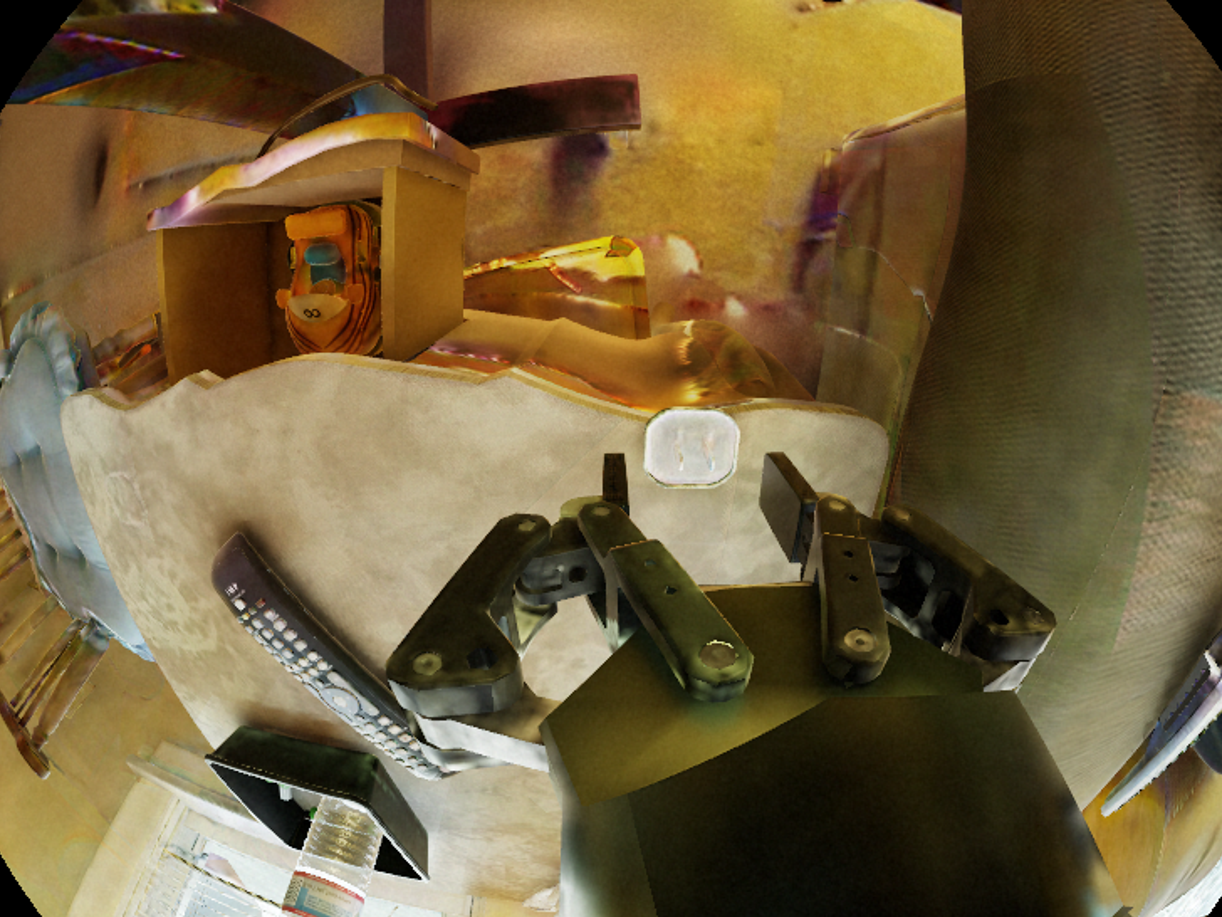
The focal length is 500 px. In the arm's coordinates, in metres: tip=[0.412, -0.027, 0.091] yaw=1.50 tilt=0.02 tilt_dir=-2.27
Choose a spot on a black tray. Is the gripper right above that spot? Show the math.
Black tray: at (356, 775)
Where the gripper would land: (680, 437)
Error right in the image: about -0.221 m
Error up in the image: about -0.245 m
Image right, in the arm's axes = (cos(yaw), sin(yaw)) = (cos(1.50), sin(1.50)) = (0.071, 0.997)
Image up, in the arm's axes = (-sin(yaw), cos(yaw)) = (-0.997, 0.071)
Move = error right * image right + error up * image up = -0.221 * (0.071, 0.997) + (-0.245) * (-0.997, 0.071) = (0.229, -0.238) m
New position = tip + move = (0.412, -0.027) + (0.229, -0.238) = (0.641, -0.265) m
Length of the move = sqrt(0.229^2 + (-0.238)^2) = 0.330 m
Lined up (within 0.02 m)? 0.330 >= 0.02, so no
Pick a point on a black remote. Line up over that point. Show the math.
Black remote: at (319, 662)
Where the gripper would land: (680, 437)
Error right in the image: about -0.198 m
Error up in the image: about -0.121 m
Image right, in the arm's axes = (cos(yaw), sin(yaw)) = (cos(1.50), sin(1.50)) = (0.071, 0.997)
Image up, in the arm's axes = (-sin(yaw), cos(yaw)) = (-0.997, 0.071)
Move = error right * image right + error up * image up = -0.198 * (0.071, 0.997) + (-0.121) * (-0.997, 0.071) = (0.107, -0.206) m
New position = tip + move = (0.412, -0.027) + (0.107, -0.206) = (0.519, -0.233) m
Length of the move = sqrt(0.107^2 + (-0.206)^2) = 0.232 m
Lined up already (within 0.02 m)? 0.232 >= 0.02, so no
